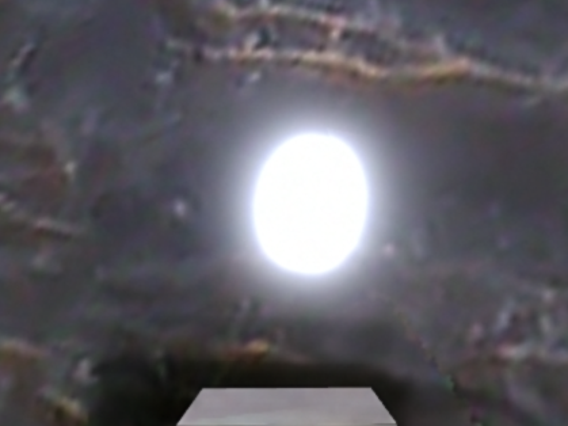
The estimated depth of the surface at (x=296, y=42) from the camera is 24.6 centimetres.
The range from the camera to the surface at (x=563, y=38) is 24.6 centimetres.
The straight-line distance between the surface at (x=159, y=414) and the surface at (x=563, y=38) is 18.7 centimetres.
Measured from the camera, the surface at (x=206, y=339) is 23.6 centimetres away.
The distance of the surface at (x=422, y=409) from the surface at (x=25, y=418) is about 12.8 centimetres.
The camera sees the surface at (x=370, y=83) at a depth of 24.4 centimetres.
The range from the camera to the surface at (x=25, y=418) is 23.4 centimetres.
